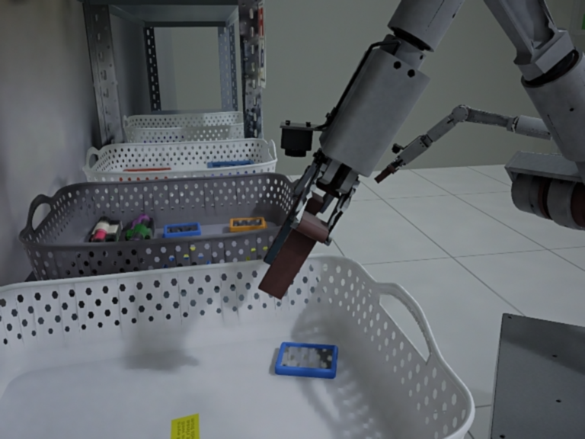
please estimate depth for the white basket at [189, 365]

~450 millimeters

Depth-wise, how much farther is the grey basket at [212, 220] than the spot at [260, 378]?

~374 millimeters

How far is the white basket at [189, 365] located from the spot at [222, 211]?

~387 millimeters

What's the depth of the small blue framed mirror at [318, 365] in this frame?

~437 millimeters

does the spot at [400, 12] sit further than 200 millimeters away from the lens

yes

